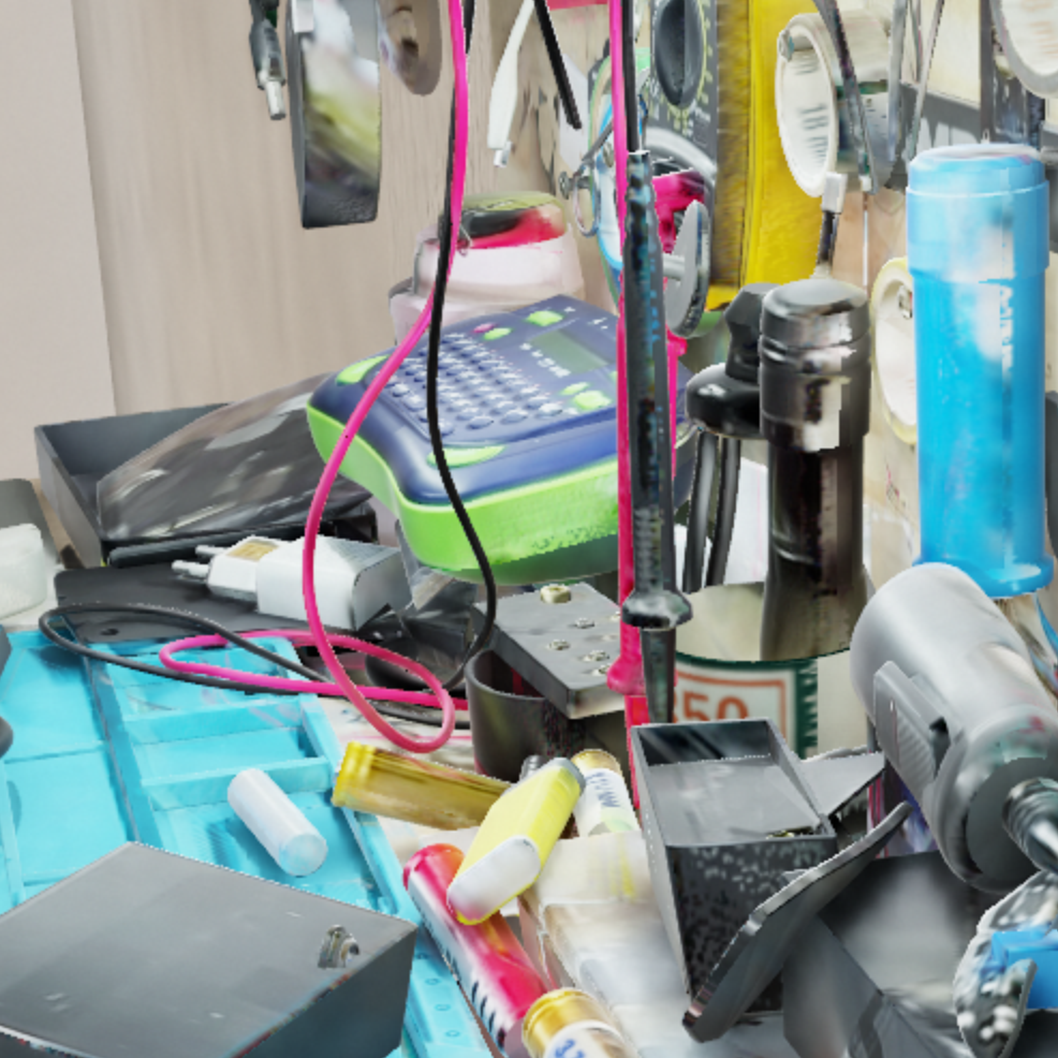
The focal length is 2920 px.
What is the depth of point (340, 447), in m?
0.750
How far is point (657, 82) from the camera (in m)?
0.816
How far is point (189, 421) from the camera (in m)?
1.135
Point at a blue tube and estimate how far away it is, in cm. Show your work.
Position in the image: (968, 314)
Opposite edges: (908, 261), (1049, 259)
Span in pixels = sqrt((1049 - 908)^2 + (261 - 259)^2) = 141 px
Real span: about 3.0 cm
Depth = focal length * real span / span in pixels = 2920 * 3.0 / 141 = 62.1 cm
